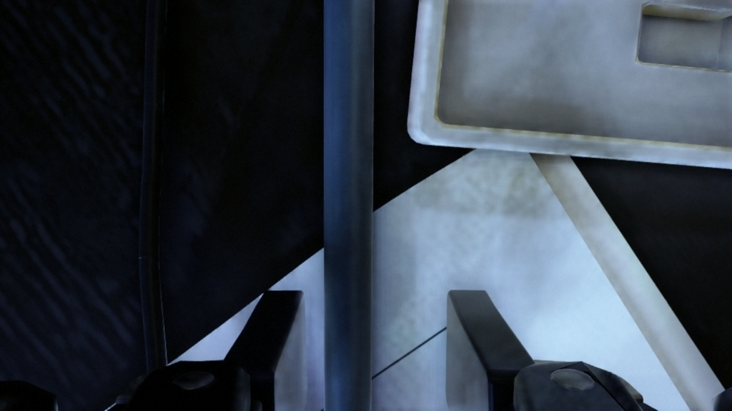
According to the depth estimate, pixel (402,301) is 11.6 cm from the camera.
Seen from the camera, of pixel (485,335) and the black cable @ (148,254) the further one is the black cable @ (148,254).
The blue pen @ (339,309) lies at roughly 10.7 cm from the camera.
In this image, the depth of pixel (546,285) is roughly 11.7 cm.
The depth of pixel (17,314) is 11.9 cm.
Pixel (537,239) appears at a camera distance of 11.5 cm.
